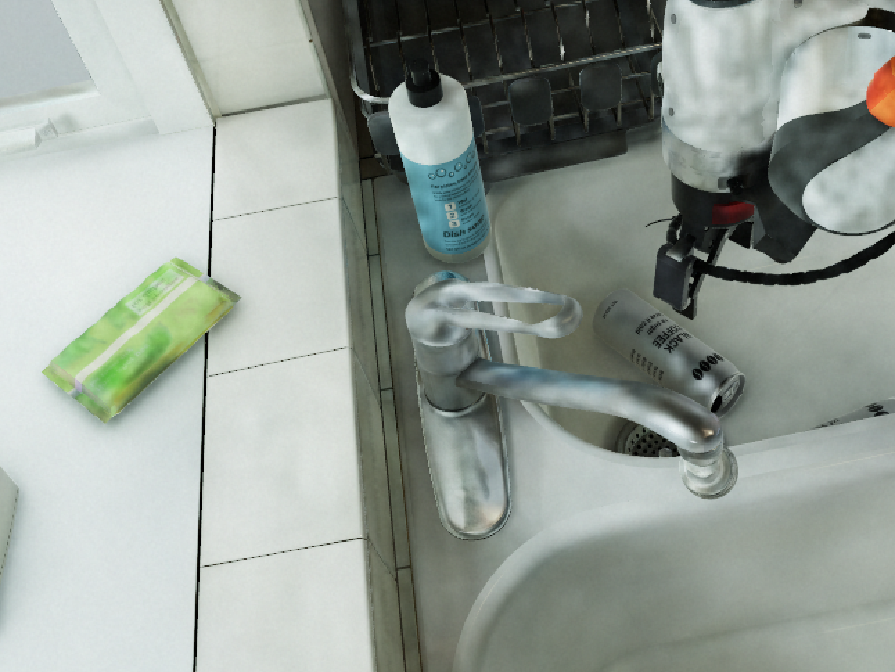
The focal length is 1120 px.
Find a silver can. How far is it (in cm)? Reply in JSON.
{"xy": [647, 347], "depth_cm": 107.7}
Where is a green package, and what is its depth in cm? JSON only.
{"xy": [153, 329], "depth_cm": 83.0}
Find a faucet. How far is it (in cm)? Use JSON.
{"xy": [460, 484], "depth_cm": 82.1}
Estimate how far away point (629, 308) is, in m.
1.10
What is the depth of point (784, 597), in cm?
94.1
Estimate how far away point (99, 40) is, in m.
0.93
